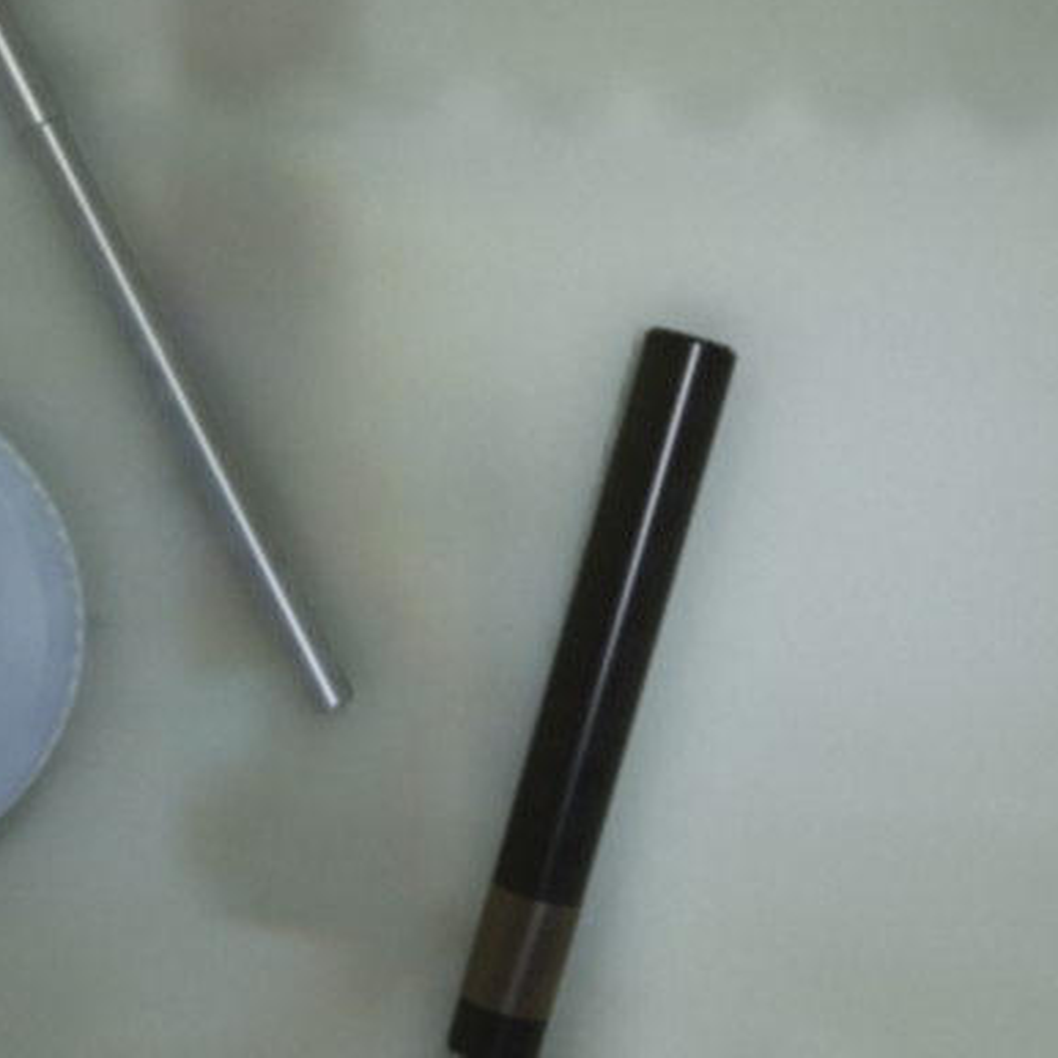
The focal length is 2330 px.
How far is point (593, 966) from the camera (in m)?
0.369
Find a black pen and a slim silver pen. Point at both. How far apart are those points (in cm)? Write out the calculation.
Black pen: at (596, 735), depth ≈ 35.3 cm
Slim silver pen: at (94, 239), depth ≈ 35.3 cm
Gap across the image ≈ 10.7 cm
Depth gap = 35.3 - 35.3 = 0.0 cm
Straight-line distance = √(gap across the image² + depth gap²) = √(10.7² + 0.0²) = 10.7 cm
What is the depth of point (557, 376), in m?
0.366
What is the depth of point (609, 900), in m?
0.369
